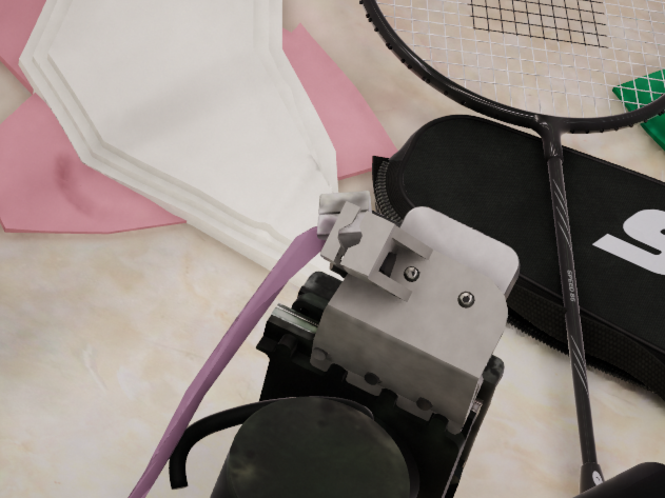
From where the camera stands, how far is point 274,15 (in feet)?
3.567

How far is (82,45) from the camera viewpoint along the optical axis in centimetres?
102.1

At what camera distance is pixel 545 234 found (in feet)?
3.229

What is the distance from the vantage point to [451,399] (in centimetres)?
66.7

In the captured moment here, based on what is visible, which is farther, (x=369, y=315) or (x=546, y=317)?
(x=546, y=317)

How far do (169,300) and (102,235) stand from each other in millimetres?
50

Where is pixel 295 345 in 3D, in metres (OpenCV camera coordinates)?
(-0.013, 0.034, 0.695)

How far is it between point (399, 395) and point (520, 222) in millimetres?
315

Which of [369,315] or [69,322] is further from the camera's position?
[69,322]

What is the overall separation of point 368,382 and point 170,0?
0.423 metres

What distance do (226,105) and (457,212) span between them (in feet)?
0.433

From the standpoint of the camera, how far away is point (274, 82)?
103.7cm

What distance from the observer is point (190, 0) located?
3.468ft

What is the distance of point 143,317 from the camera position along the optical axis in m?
0.929

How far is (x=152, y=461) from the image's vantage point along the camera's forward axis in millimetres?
621

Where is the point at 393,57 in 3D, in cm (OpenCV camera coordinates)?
(3.4, -10.6, 109.8)

